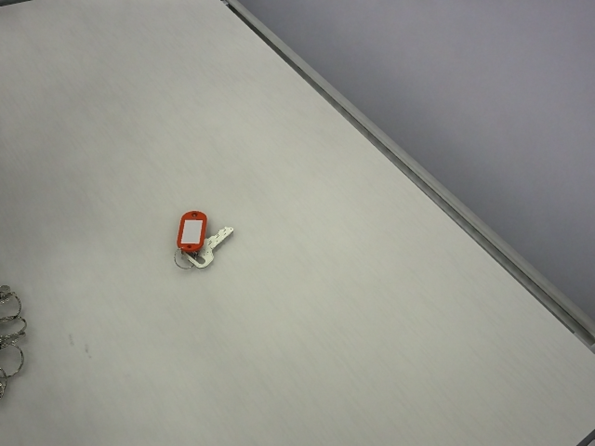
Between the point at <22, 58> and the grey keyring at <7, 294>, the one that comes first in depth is the grey keyring at <7, 294>.
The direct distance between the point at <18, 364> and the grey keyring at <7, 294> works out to 2.3 inches.
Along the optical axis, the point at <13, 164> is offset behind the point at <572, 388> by 3.0 inches.
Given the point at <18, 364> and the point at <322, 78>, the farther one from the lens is the point at <322, 78>.
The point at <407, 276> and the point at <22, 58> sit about 18.0 inches from each other.
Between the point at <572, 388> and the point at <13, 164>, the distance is 19.5 inches.
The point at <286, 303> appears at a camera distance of 18.2 inches.
